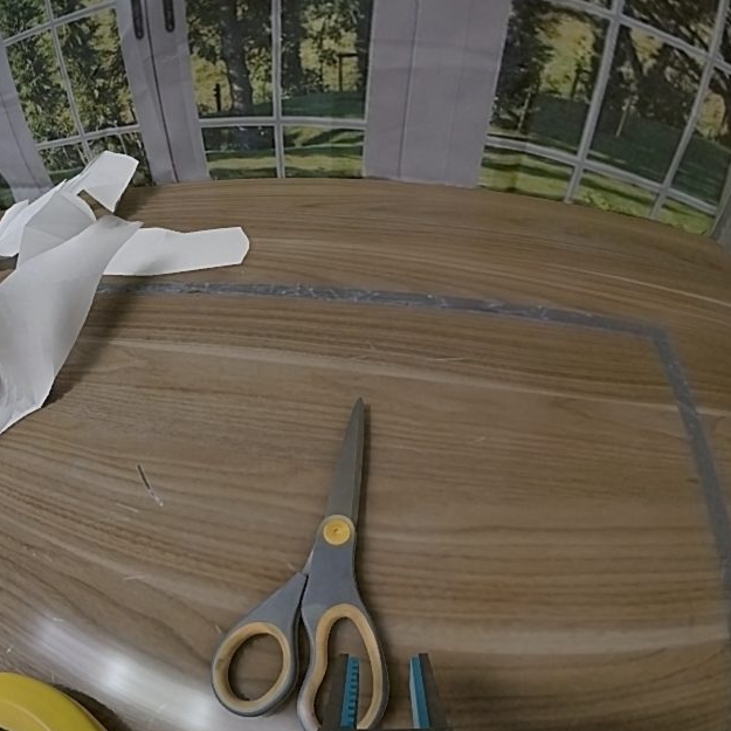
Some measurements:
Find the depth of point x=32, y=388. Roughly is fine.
28 cm.
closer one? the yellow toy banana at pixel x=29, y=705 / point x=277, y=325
The yellow toy banana at pixel x=29, y=705.
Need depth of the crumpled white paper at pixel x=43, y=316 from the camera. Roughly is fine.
28 cm.
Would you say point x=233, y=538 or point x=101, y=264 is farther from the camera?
Point x=101, y=264.
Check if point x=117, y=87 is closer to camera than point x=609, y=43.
No.
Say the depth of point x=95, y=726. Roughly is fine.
12 cm.
